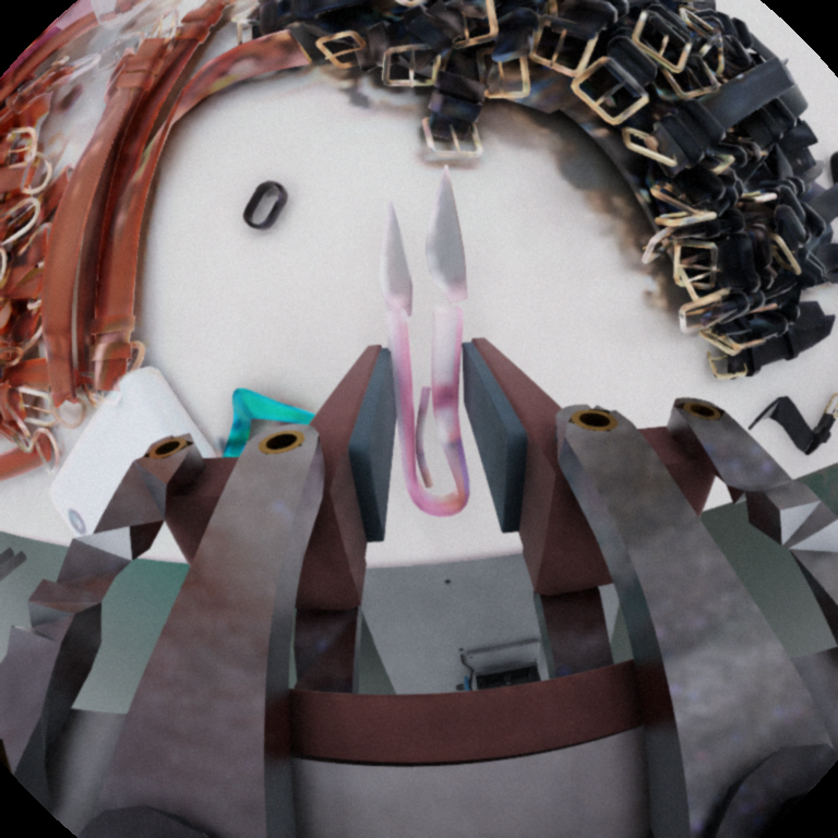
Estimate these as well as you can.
Side of the black strap located at (785, 217) with respect to the end effector: left or right?
Answer:
Should be right.
left or right of the jaws: the brown strap located at (78, 213)
Answer:
Left for the brown strap located at (78, 213).
Is the black buckled strap located at (801, 338) or the teal fabric strip located at (263, 408) nearer my end effector?
Answer:
That would be the teal fabric strip.
